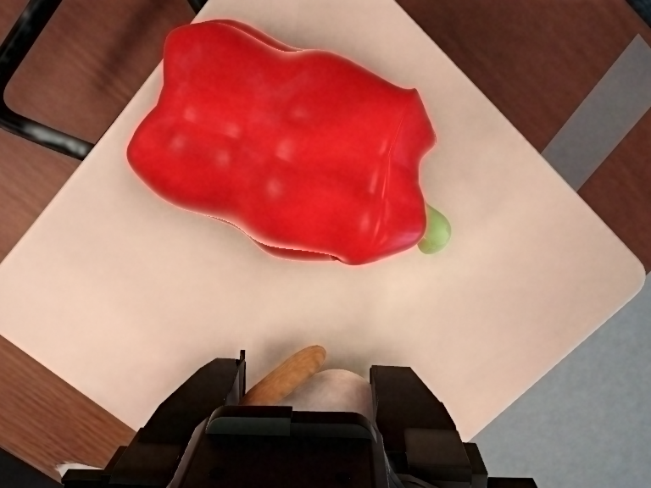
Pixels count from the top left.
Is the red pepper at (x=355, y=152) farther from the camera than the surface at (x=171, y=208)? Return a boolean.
false
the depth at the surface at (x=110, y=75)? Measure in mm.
227 millimeters
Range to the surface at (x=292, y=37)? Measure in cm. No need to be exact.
13 centimeters
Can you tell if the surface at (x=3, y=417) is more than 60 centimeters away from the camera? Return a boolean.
false
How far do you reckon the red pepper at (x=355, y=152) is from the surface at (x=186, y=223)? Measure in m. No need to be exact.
0.07 meters
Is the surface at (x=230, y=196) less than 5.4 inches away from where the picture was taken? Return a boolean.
true
